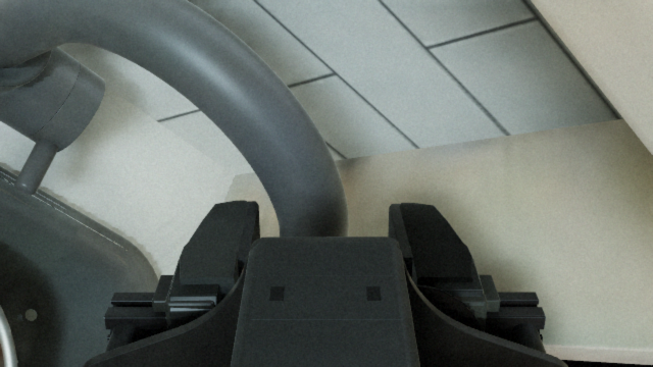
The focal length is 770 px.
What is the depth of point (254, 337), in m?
0.117
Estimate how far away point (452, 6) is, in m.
0.204
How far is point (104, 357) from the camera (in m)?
0.155
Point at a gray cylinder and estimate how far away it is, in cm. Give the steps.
Position in the image: (92, 88)
Edges: (16, 188), (97, 74)
Size in the image = √((97 − 16)² + (188 − 74)²) = 140 px
Real size ≈ 4.8 cm
Distance from the camera = focal length × real size ÷ size in the image = 770 × 4.8 ÷ 140 = 26.4 cm
